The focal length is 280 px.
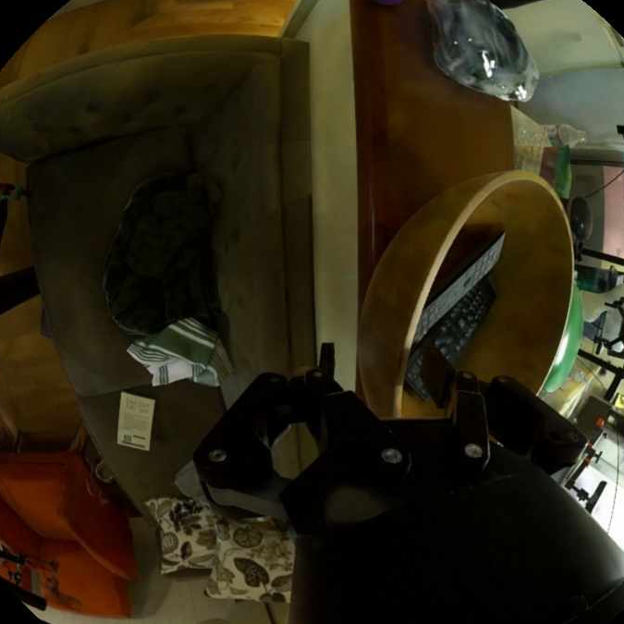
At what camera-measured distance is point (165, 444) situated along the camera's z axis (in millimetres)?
919

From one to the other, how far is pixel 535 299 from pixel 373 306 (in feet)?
0.838

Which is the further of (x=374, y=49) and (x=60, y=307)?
(x=60, y=307)

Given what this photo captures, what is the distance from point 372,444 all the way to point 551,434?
71 millimetres

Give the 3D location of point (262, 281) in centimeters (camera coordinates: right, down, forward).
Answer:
(-10.6, -6.5, 59.8)

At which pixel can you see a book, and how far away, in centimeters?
[130,418], 80.3 centimeters

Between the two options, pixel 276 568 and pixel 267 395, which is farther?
pixel 276 568

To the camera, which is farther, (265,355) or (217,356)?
(217,356)

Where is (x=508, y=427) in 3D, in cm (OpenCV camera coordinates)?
(9.4, 5.5, 10.5)

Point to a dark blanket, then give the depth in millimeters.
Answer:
(174, 259), 664 millimeters

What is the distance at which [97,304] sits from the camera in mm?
692

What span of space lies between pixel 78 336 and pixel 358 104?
37.40 inches

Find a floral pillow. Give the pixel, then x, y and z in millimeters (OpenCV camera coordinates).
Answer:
(179, 543), at (-579, 965, 829)

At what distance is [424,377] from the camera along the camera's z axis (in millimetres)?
155

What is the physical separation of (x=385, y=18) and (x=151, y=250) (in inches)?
25.70

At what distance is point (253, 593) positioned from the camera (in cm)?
74.0

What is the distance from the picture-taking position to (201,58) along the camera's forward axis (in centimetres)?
40.8

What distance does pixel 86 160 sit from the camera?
21.89 inches

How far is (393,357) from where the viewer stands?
146mm

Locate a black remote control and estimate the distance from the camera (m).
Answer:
(455, 287), 0.241 m

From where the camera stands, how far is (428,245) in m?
0.139
